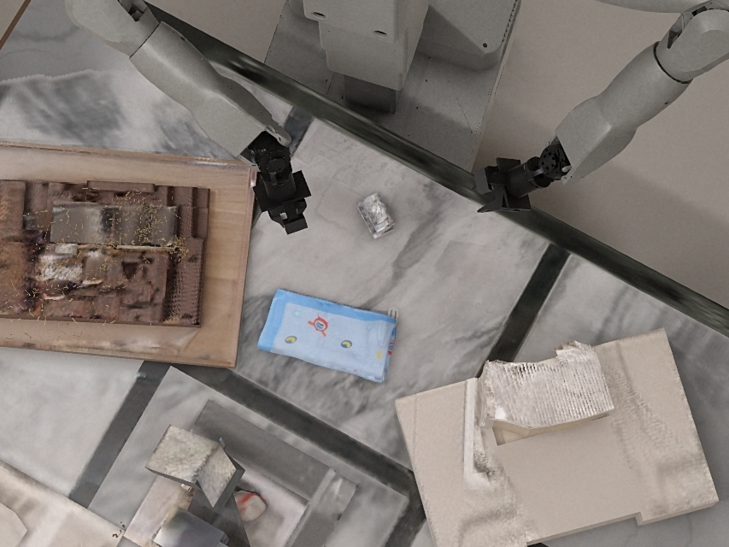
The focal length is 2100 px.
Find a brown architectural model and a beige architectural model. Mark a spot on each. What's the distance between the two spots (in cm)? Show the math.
Brown architectural model: at (120, 279), depth ~ 424.5 cm
Beige architectural model: at (637, 426), depth ~ 408.2 cm
Offset across the image ~ 105.6 cm
Depth offset = 424.5 - 408.2 = 16.3 cm
Total distance = sqrt(offset across the image**2 + depth offset**2) = sqrt(105.6**2 + 16.3**2) = 106.9 cm
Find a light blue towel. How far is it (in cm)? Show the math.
Pixel: (314, 336)
Edge pixels: (269, 311), (393, 346)
Span in the image = sqrt((393 - 269)**2 + (346 - 311)**2) = 129 px
Real span ~ 25.9 cm
Depth = focal length * real span / span in the image = 2100 * 25.9 / 129 = 421.6 cm
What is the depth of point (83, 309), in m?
4.231
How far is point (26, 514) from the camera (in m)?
4.184
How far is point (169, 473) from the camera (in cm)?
400.3
